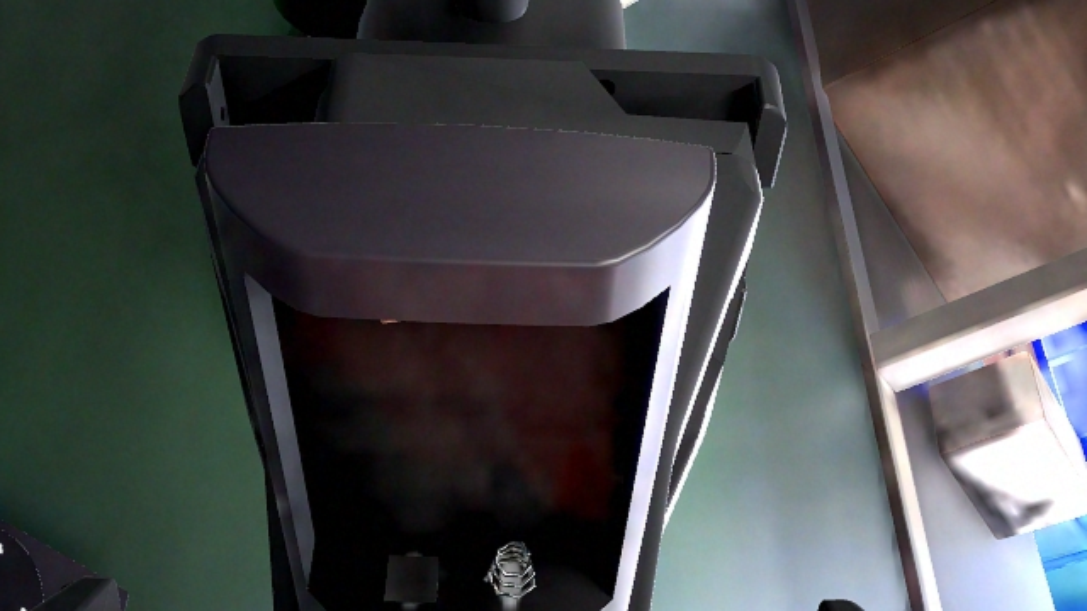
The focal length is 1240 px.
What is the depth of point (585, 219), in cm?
9.9
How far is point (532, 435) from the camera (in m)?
0.133
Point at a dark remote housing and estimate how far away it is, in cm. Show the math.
Position in the image: (486, 345)
Endpoints: (247, 366), (677, 366)
Size in the image = 677 - 247 = 430 px
Physical size ≈ 4.0 cm
Depth = focal length * physical size / size in the image = 1240 * 4.0 / 430 = 11.5 cm
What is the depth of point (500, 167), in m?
0.102
